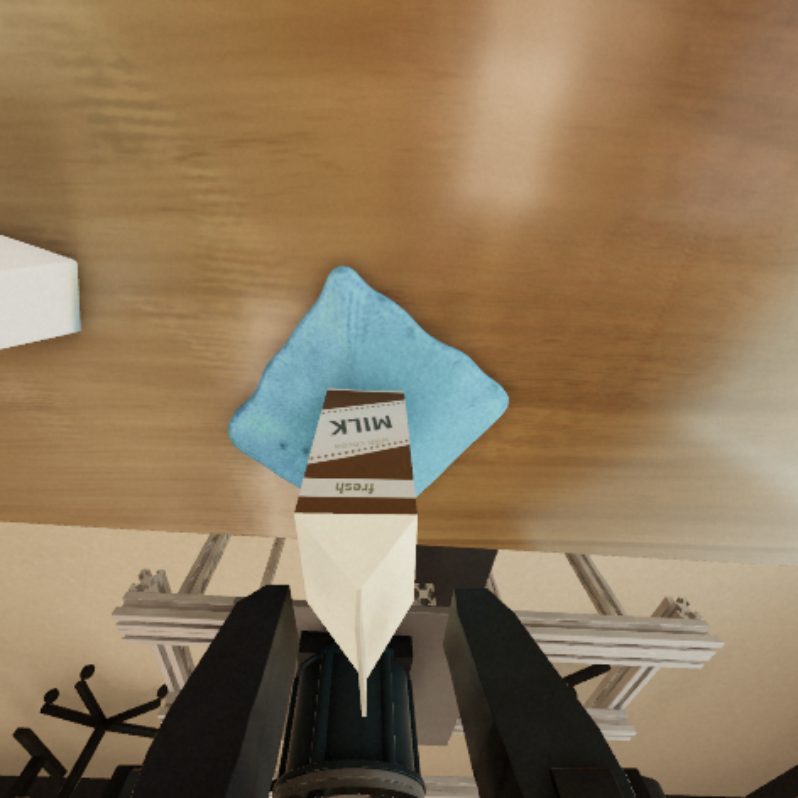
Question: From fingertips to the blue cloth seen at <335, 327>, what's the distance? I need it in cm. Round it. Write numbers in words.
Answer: Eleven centimetres.

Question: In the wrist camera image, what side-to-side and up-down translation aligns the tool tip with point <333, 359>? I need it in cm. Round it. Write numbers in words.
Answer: Left: two centimetres / up: four centimetres.

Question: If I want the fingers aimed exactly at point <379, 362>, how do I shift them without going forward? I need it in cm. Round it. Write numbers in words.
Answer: Right: zero centimetres / up: four centimetres.

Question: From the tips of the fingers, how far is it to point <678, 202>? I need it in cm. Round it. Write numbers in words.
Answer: Nineteen centimetres.

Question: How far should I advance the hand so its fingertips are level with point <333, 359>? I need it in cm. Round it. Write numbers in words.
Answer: Nine centimetres.

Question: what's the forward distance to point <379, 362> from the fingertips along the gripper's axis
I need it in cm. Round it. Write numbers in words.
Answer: Nine centimetres.

